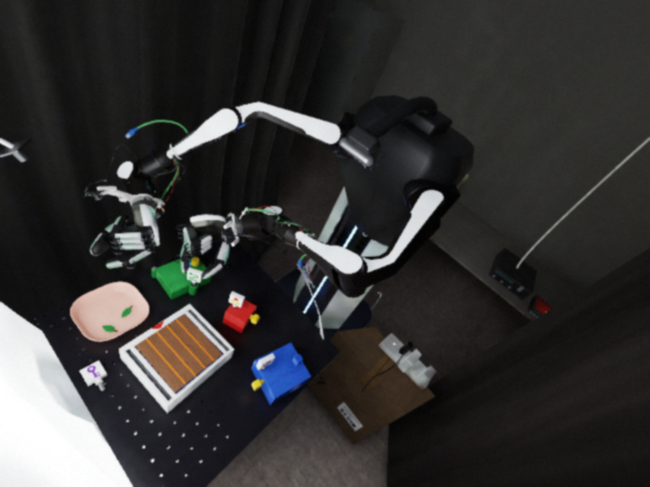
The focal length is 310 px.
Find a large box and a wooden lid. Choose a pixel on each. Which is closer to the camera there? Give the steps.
Large box: pixel (139, 371), depth ≈ 62.5 cm
Wooden lid: pixel (195, 350), depth ≈ 68.9 cm
Depths: 62.5 < 68.9
Closer: large box
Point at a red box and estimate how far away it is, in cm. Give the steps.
Pixel: (234, 318)
Edges: (228, 307), (254, 323)
Size in pixels = sqrt((254 - 228)^2 + (323 - 307)^2) = 31 px
Physical size ≈ 7.5 cm
Distance = focal length * physical size / size in pixels = 310 * 7.5 / 31 = 75.0 cm
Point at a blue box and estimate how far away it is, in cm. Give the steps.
Pixel: (294, 373)
Edges: (252, 388), (302, 358)
Size in pixels = sqrt((302 - 252)^2 + (388 - 358)^2) = 58 px
Physical size ≈ 12.6 cm
Distance = focal length * physical size / size in pixels = 310 * 12.6 / 58 = 67.3 cm
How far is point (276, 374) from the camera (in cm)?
71.5
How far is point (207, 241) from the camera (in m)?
0.76
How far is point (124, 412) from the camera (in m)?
0.61
